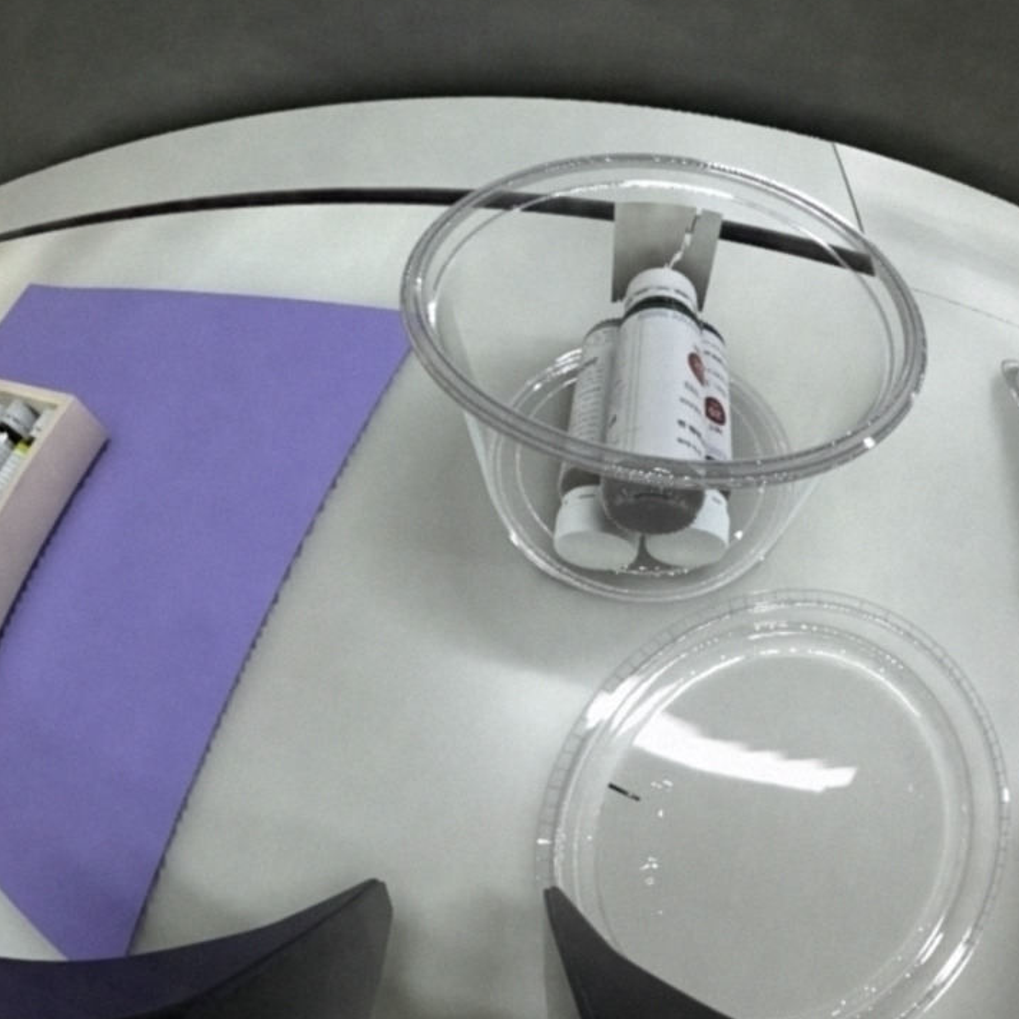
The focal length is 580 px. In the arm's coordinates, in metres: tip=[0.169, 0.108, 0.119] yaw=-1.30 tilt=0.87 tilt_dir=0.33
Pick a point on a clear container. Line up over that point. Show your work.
Clear container: pixel (811, 359)
Where the gripper would land: (486, 883)
Error right in the picture ≈ 0.094 m
Error up in the picture ≈ 0.130 m
Picture right, in the arm's axes = (cos(yaw), sin(yaw)) = (cos(-1.30), sin(-1.30)) = (0.267, -0.964)
Picture up, in the arm's axes = (-sin(yaw), cos(yaw)) = (0.964, 0.267)
Move = error right · picture right + error up · picture up = 0.094 · (0.267, -0.964) + 0.130 · (0.964, 0.267) = (0.150, -0.056) m
Target = tip + move = (0.169, 0.108) + (0.150, -0.056) = (0.319, 0.052) m
Length of the move = √(0.150² + (-0.056)²) = 0.160 m
Lined up before moving (within 0.02 m)? 0.160 ≥ 0.02, so no
